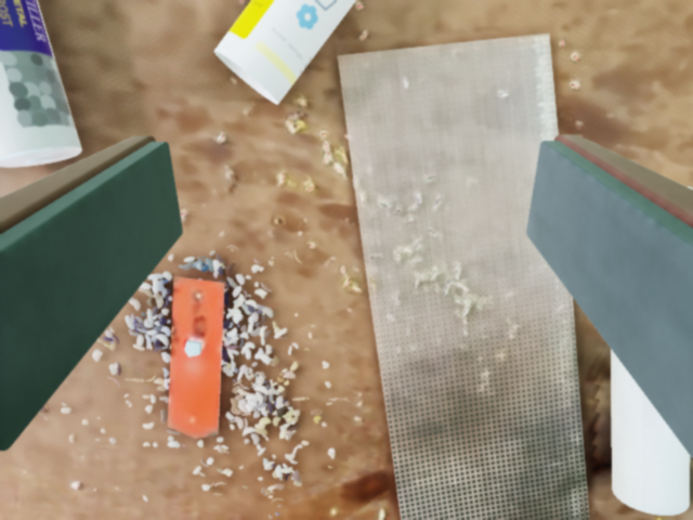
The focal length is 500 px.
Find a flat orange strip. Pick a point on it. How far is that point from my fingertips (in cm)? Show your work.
Where the fingertips would meet: pixel (353, 174), depth ~ 10.9 cm
Flat orange strip: pixel (187, 390), depth ~ 34.2 cm
Ahead = object depth - fingertip depth = 34.2 - 10.9 = 23.3 cm
Right of the fingertips ~ -10.9 cm
Down from the fingertips ~ 10.7 cm
Straight-line distance = sqrt(ahead**2 + right**2 + down**2) = sqrt(23.3**2 + (-10.9)**2 + 10.7**2) = 27.9 cm
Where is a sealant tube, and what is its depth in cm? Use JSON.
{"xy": [283, 43], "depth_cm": 28.4}
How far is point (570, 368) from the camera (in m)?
0.366
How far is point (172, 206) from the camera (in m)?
0.100
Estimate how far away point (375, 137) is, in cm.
33.6
